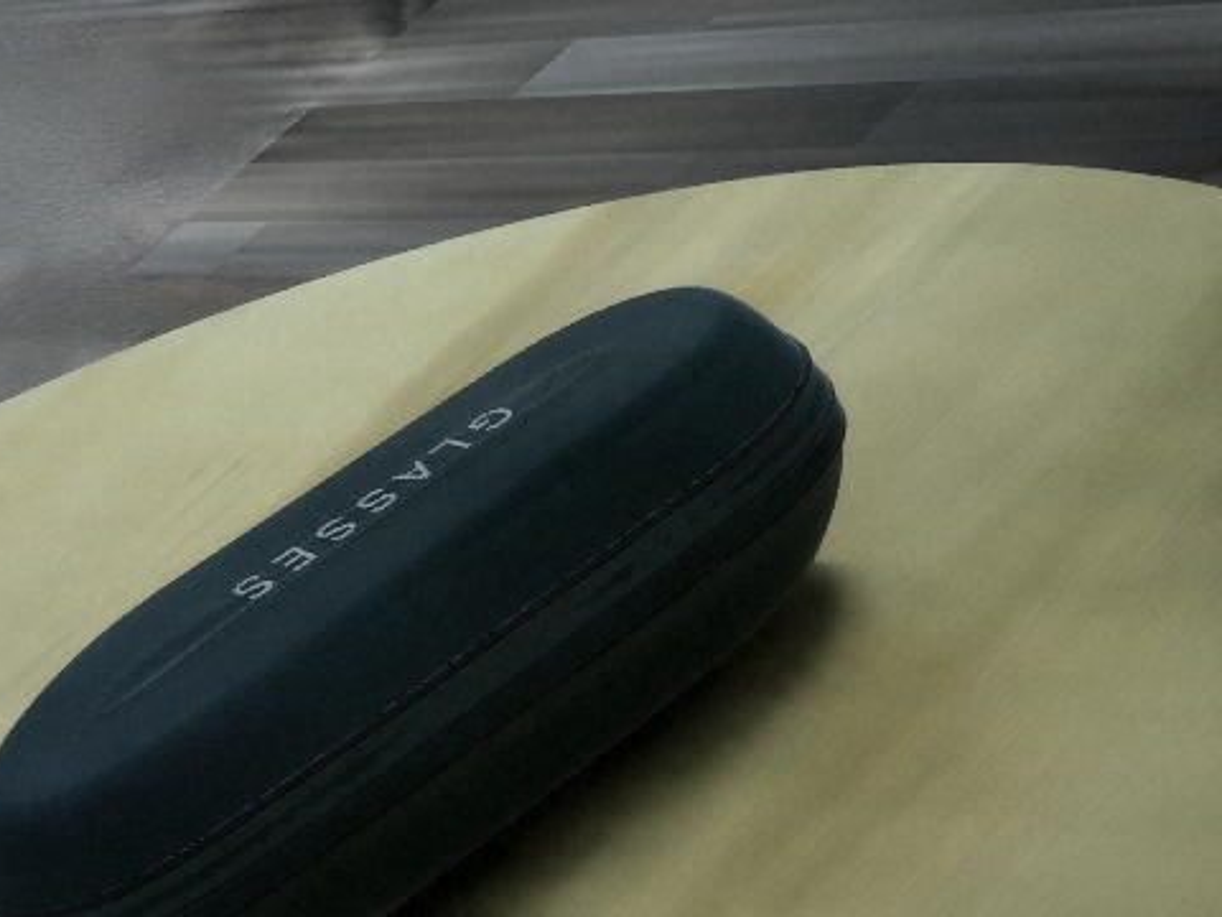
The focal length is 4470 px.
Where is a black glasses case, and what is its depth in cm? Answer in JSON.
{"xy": [367, 643], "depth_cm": 71.4}
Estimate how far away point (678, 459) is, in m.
0.730
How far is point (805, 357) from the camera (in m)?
0.754
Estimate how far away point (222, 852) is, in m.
0.702
